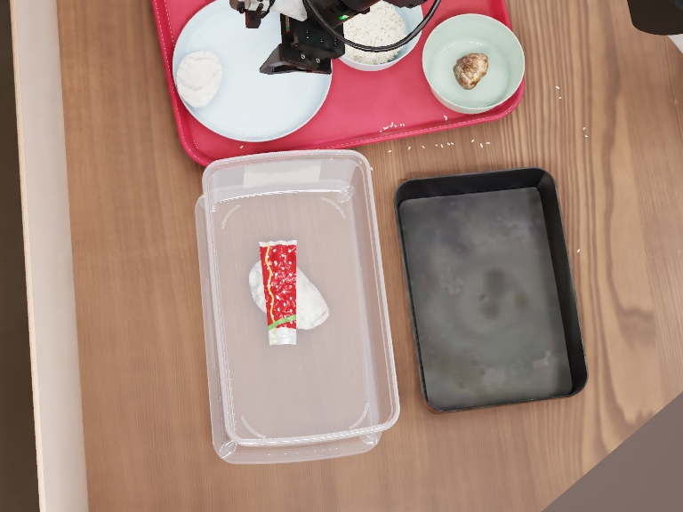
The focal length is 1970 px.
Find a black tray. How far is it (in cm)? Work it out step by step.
Position in the image: (517, 276)
Edges: (474, 172), (508, 406)
Apparent size = sqrt((508 - 474)^2 + (406 - 172)^2) = 236 px
Physical size: about 27.0 cm
Distance = focal length * physical size / apparent size = 1970 * 27.0 / 236 = 225.4 cm
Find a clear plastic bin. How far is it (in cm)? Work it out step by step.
Position in the image: (273, 386)
Edges: (285, 151), (315, 443)
Apparent size = sqrt((315 - 285)^2 + (443 - 151)^2) = 294 px
Physical size: about 32.5 cm
Distance = focal length * physical size / apparent size = 1970 * 32.5 / 294 = 217.8 cm
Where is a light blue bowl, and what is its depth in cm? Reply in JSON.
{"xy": [400, 53], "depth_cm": 232.3}
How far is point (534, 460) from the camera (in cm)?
220.7
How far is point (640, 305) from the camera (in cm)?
226.8
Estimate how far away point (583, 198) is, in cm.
230.0
